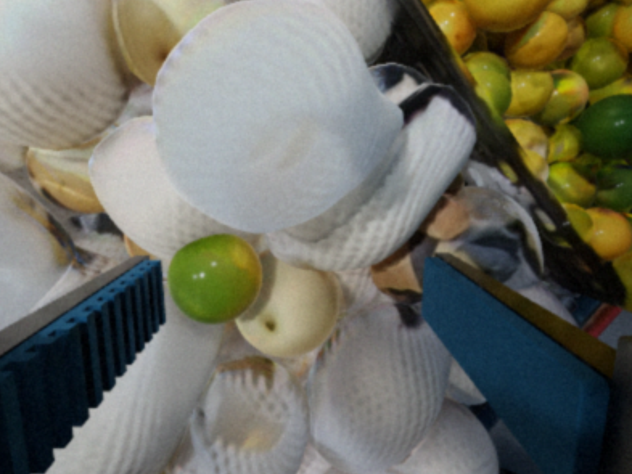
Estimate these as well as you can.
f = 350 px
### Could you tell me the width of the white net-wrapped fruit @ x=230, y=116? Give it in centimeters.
8.8 cm

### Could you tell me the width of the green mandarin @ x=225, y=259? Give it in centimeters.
5.4 cm

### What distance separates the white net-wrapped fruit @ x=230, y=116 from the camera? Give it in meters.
0.118 m

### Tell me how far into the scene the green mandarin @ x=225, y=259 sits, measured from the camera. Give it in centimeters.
19.6 cm

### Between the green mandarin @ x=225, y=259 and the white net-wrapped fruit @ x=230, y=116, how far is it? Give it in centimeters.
10.0 cm

